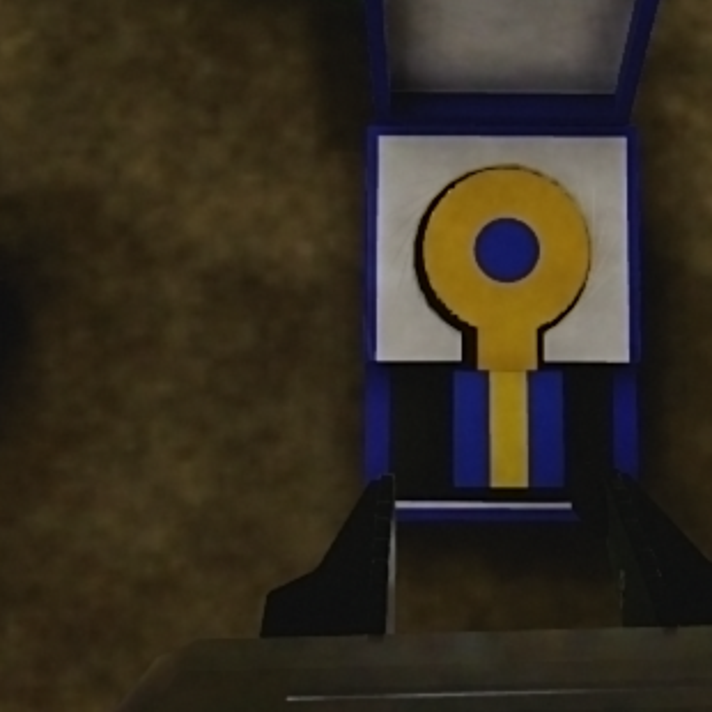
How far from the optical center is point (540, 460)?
19.2 cm

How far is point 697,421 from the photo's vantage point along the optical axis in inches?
8.53

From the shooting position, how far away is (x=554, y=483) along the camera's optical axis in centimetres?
19.2

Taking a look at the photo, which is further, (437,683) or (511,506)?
(511,506)

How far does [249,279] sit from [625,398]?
7.3 cm

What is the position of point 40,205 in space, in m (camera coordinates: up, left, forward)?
(0.029, 0.059, 0.227)

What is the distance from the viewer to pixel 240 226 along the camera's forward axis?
0.735 ft

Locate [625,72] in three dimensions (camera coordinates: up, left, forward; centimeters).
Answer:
(4.5, -4.3, 18.2)

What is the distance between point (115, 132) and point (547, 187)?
0.278 ft

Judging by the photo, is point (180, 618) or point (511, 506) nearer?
point (511, 506)

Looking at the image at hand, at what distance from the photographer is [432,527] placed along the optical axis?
0.721ft

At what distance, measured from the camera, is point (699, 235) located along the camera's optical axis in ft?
0.713

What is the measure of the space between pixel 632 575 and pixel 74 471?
11.6 cm

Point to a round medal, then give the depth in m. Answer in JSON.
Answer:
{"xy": [513, 256], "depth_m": 0.195}

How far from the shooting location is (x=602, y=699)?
4.1 centimetres

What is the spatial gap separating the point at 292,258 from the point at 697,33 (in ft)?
0.290

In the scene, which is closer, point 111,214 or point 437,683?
point 437,683

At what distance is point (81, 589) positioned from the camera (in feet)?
0.736
